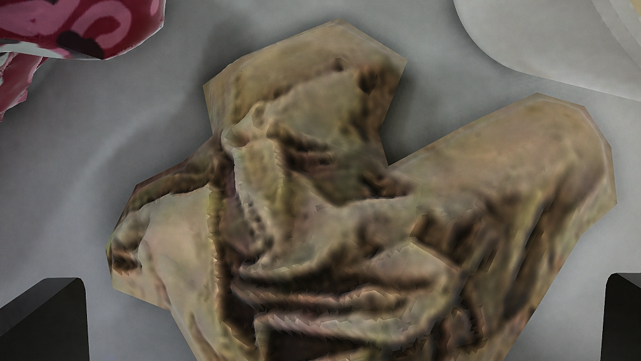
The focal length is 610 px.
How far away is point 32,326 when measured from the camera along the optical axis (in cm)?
8.2

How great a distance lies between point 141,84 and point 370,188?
0.071 metres

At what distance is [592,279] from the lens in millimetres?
172

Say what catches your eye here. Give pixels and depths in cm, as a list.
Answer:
- crumpled brown paper (434, 279): 11.8 cm

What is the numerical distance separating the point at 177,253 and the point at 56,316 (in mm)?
44

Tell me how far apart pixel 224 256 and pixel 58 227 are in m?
0.067

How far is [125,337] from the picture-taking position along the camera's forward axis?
0.570ft

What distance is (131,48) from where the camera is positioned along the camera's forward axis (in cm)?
12.7

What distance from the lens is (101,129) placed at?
0.165m

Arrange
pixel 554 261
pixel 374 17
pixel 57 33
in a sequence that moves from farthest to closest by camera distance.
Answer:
1. pixel 374 17
2. pixel 554 261
3. pixel 57 33

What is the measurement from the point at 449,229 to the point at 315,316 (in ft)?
0.103

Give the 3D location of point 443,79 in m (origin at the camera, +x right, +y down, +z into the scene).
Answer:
(0.033, -0.027, 0.164)

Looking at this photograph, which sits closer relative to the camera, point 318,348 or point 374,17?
point 318,348

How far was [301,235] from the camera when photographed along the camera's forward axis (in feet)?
0.392

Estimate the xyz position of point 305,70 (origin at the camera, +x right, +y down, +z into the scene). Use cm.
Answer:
(-0.3, -2.5, 13.6)

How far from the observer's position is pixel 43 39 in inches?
4.30

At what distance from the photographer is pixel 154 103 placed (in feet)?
0.538

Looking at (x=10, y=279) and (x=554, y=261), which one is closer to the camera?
(x=554, y=261)
